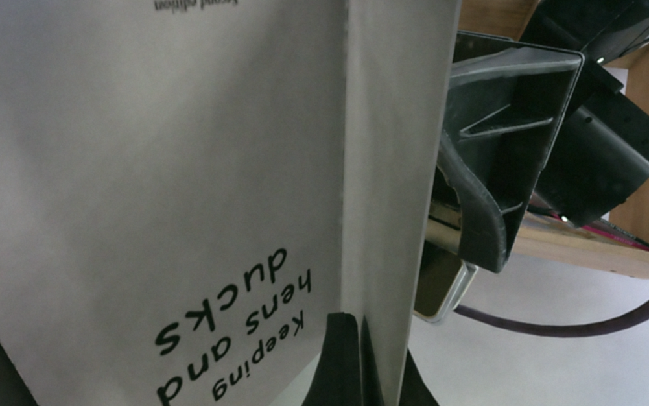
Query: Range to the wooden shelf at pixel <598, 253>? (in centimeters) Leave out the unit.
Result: 55.6
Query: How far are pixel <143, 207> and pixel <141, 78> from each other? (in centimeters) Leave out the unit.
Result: 3.2
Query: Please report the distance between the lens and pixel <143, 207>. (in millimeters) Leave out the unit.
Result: 105
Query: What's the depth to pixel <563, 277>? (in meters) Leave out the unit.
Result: 0.772
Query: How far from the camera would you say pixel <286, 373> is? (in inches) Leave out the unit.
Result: 7.8
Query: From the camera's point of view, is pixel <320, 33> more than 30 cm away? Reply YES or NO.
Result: NO
